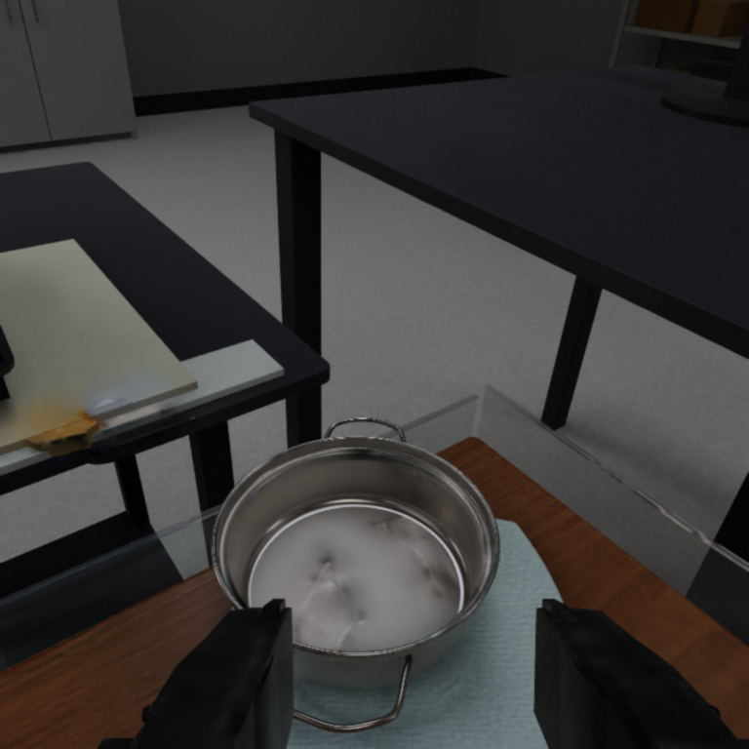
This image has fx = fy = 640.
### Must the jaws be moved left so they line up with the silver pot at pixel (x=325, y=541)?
Yes.

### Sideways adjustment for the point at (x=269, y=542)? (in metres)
Something like 0.050 metres left.

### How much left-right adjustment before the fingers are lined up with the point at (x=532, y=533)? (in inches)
2.4 inches right or so.

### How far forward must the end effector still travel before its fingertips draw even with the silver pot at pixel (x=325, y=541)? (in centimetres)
12.6 centimetres from the fingertips.

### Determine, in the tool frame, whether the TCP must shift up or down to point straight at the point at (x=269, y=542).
You'd move down.

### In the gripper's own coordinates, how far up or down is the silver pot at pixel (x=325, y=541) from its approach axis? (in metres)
It's 0.019 metres down.

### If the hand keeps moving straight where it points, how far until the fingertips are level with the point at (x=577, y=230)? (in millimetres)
Around 323 millimetres forward.

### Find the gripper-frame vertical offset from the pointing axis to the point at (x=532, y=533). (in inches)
Move 0.9 inches down.

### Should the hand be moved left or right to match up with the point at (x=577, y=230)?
Right, no doubt.

